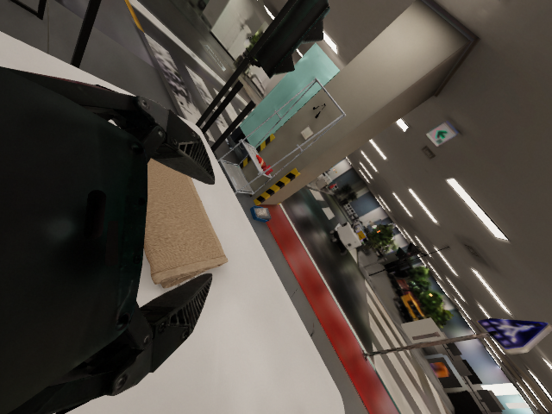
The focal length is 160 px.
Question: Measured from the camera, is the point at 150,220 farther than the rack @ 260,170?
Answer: No

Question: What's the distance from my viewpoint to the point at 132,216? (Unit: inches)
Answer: 2.6

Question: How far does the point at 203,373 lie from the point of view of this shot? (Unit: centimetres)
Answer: 28.7

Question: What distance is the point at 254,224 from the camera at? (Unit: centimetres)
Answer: 209.9

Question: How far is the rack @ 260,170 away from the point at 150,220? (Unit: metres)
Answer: 1.773

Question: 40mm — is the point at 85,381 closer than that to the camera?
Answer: No

